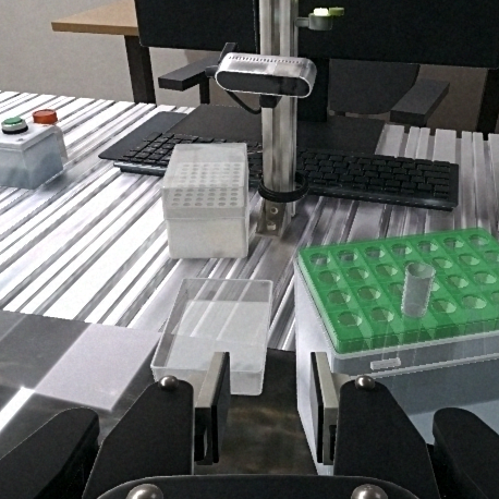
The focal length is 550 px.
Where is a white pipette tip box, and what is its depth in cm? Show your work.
Position in the image: (208, 182)
Opposite edges: (162, 201), (249, 200)
Size in the image = √((249 - 162)² + (201 - 200)²) = 87 px
True size ≈ 8.9 cm
Distance = focal length · true size / size in the image = 550 · 8.9 / 87 = 56.3 cm
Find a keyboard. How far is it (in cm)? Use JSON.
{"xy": [408, 174], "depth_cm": 68.9}
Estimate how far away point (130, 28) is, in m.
1.689
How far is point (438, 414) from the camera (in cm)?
12.5
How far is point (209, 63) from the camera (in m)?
1.440
